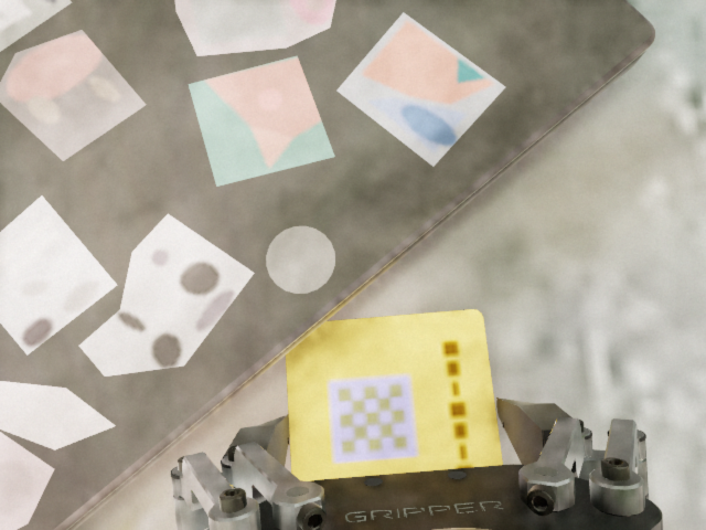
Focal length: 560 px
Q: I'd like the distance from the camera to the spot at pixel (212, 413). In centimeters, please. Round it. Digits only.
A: 21
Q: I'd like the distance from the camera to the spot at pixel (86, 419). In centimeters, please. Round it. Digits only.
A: 20
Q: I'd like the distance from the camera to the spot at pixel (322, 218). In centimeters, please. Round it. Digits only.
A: 21
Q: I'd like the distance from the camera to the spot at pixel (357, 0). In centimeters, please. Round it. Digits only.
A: 23
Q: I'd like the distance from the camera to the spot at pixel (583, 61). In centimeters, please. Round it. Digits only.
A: 23
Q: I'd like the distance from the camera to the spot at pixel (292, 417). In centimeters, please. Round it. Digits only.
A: 22
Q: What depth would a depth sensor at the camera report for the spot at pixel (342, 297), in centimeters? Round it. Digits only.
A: 21
